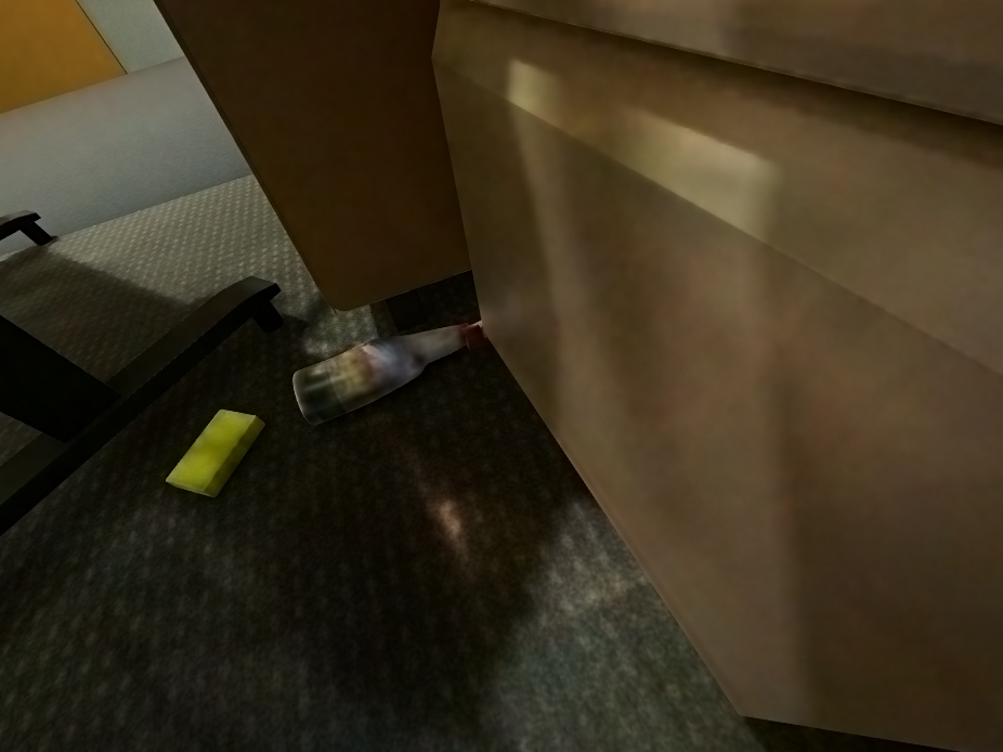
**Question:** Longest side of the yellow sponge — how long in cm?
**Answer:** 11.6 centimeters

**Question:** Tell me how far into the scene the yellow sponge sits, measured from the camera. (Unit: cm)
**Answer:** 48.2 centimeters

